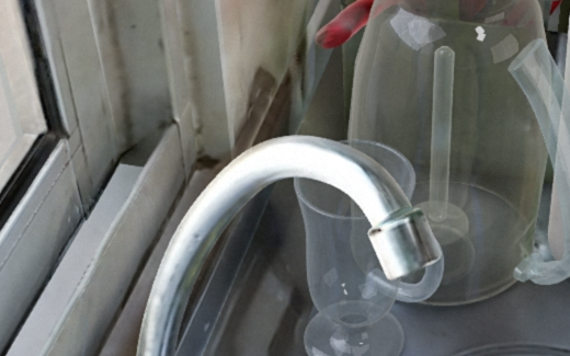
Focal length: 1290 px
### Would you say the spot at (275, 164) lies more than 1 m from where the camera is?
no

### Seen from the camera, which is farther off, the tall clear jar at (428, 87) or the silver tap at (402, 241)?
the tall clear jar

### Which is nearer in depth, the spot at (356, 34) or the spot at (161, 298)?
the spot at (161, 298)

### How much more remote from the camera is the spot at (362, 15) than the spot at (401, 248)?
0.251 m

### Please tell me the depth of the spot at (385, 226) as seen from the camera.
0.465 m

